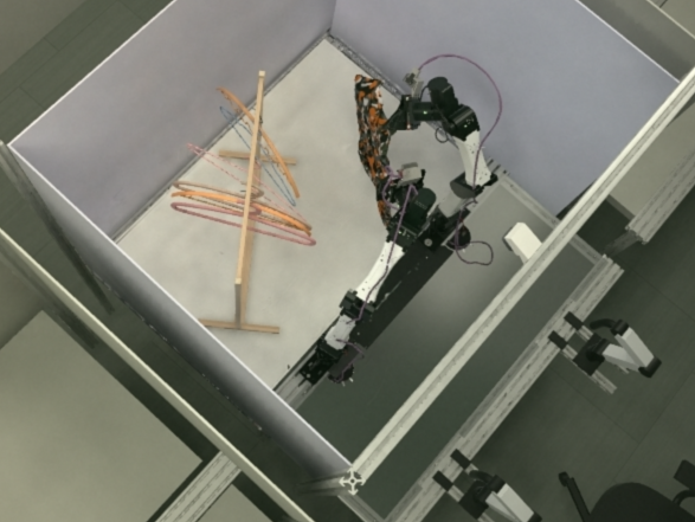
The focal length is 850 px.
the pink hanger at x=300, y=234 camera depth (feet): 7.9
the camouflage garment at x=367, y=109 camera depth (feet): 8.3
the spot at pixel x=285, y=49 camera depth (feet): 9.4
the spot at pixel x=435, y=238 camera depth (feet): 9.5
